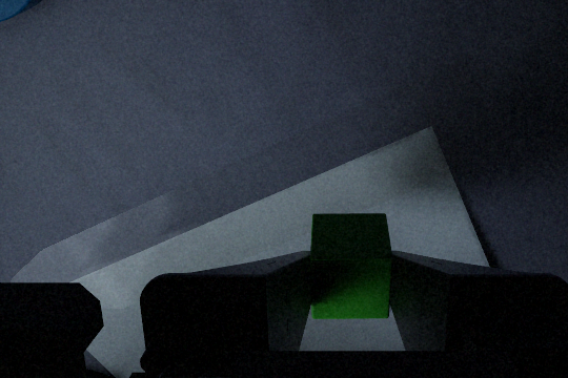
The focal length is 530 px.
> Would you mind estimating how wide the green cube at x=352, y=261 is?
2.6 centimetres.
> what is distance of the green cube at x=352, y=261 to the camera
17.1 centimetres.
